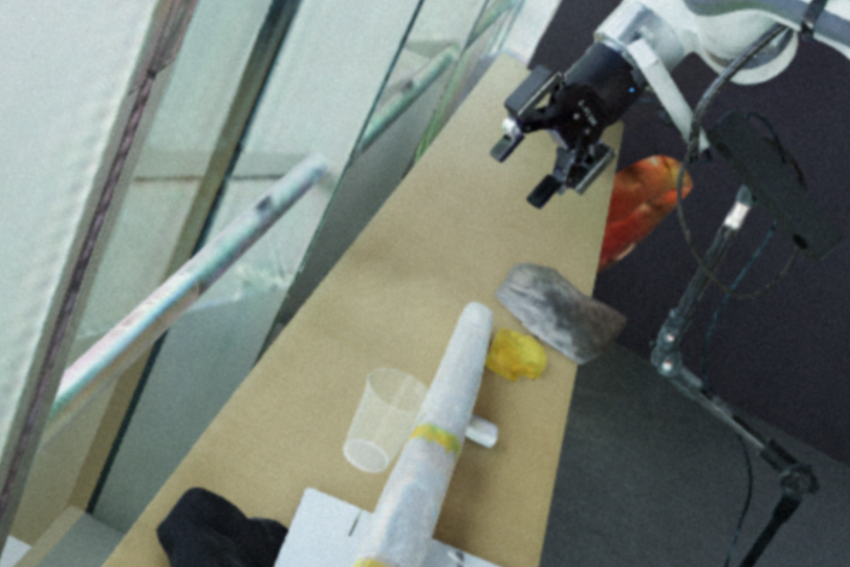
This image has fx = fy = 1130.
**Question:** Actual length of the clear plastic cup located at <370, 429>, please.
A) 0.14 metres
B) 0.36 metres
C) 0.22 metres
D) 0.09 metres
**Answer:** A

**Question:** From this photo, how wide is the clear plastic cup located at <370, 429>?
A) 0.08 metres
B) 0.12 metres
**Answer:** A

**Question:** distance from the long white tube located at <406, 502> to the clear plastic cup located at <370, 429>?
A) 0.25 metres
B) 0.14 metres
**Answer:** B

